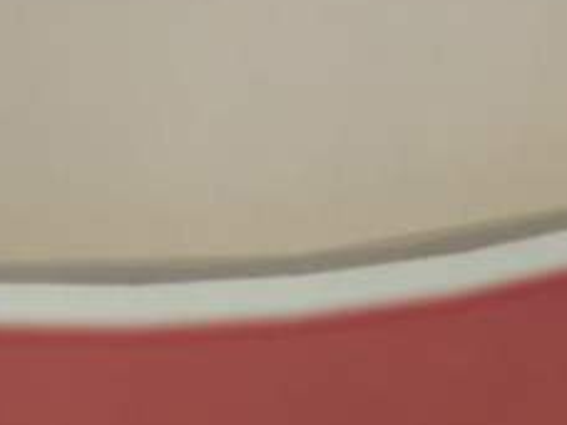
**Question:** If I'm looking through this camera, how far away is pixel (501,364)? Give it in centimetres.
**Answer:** 3.7 centimetres

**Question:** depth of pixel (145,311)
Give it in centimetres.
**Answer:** 3.3 centimetres

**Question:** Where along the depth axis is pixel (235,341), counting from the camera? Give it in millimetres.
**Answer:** 34 millimetres

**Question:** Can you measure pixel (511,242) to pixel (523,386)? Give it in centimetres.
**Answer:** 0.4 centimetres

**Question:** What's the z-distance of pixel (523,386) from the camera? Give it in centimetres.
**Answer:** 3.7 centimetres

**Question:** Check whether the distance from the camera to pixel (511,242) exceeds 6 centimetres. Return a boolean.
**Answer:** False

